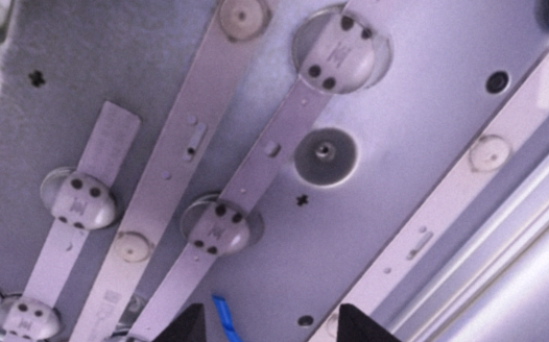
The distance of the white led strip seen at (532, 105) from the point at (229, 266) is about 5.4 inches.
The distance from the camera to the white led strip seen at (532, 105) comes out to 5.7 inches.
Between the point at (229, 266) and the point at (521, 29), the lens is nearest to the point at (521, 29).
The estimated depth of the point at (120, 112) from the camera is 5.2 inches.
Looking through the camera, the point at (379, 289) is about 7.0 inches away.
